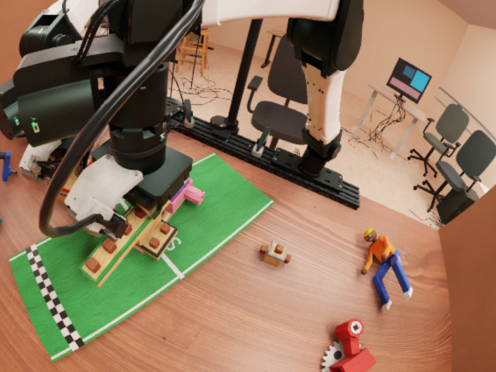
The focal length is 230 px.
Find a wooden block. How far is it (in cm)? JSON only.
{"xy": [276, 256], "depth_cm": 37.2}
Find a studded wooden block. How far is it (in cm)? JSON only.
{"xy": [155, 250], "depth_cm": 32.7}
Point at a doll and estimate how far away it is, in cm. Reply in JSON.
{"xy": [387, 260], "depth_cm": 40.7}
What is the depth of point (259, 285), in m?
0.356
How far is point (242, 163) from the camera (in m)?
0.588
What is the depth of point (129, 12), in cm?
10.7
